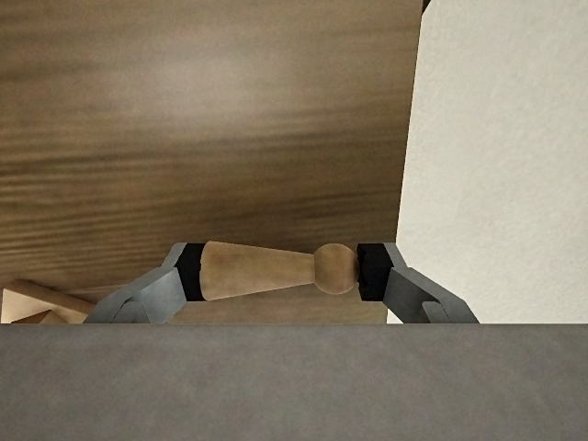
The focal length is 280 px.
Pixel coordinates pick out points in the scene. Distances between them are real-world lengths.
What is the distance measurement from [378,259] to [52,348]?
0.314 ft

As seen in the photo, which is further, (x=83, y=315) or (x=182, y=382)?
(x=83, y=315)

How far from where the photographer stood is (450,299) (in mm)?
84

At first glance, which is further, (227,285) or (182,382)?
(227,285)

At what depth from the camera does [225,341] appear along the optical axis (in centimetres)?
6.3

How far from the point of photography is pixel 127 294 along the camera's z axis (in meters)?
0.086

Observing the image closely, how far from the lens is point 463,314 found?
7.9cm

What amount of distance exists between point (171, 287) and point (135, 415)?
0.052 meters

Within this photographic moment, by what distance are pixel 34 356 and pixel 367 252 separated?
98 mm

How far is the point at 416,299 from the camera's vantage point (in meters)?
0.092

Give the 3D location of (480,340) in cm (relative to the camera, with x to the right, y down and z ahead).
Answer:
(4.3, 2.8, 6.3)

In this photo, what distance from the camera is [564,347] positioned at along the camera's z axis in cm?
6.2

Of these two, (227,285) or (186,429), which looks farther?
(227,285)

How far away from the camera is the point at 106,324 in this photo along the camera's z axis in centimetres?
6.9

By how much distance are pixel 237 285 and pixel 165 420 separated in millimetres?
54

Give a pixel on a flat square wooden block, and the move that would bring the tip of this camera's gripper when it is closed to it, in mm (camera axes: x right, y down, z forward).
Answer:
[17, 296], offset (-149, 28, 32)

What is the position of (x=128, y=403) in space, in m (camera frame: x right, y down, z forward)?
(-0.032, 0.035, 0.052)

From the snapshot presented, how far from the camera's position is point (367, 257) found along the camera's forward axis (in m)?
0.104
